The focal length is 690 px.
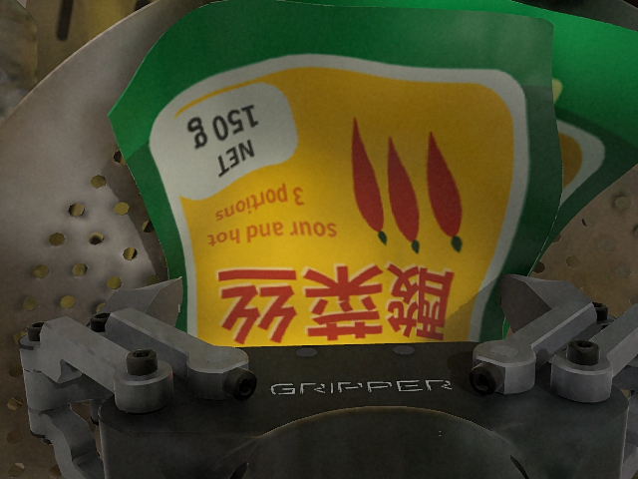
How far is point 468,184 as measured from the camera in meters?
0.21

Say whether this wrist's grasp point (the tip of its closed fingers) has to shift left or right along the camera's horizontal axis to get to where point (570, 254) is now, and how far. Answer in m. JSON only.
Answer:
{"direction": "right", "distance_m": 0.089}

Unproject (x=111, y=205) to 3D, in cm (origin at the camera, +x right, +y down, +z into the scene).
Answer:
(-7.1, -1.2, 23.8)

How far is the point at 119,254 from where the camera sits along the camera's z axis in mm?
248

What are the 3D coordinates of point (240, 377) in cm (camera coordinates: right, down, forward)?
(-1.3, 2.4, 11.9)

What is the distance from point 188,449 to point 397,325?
146 mm

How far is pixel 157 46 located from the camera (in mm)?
195

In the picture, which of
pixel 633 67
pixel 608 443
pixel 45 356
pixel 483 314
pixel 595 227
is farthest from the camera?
pixel 595 227

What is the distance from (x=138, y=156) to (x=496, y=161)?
0.11m

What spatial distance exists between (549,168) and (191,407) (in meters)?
0.13

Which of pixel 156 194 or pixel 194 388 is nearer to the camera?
pixel 194 388

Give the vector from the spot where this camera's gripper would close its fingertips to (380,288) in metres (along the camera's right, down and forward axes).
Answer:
(0.016, 0.007, 0.003)

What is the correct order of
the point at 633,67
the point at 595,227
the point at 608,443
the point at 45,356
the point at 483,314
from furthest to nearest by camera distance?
the point at 595,227 > the point at 483,314 > the point at 633,67 > the point at 45,356 > the point at 608,443

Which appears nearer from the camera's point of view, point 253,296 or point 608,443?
point 608,443

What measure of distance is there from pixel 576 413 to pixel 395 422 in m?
0.04

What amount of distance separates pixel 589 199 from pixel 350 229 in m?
0.08

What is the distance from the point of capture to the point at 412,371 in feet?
0.43

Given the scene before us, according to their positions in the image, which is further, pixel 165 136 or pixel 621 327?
pixel 165 136

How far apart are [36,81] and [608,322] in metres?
0.21

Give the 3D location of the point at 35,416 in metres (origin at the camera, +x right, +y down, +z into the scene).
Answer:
(-0.063, 0.039, 0.154)

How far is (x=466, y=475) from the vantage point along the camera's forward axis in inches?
3.17

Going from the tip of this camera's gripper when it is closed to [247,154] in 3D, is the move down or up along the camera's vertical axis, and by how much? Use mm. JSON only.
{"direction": "up", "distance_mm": 38}

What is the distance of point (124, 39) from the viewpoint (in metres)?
0.20

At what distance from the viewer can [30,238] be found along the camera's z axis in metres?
0.23

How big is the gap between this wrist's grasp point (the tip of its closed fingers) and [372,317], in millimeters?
23

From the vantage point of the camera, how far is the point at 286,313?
0.24 m

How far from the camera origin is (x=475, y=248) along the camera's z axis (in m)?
0.22
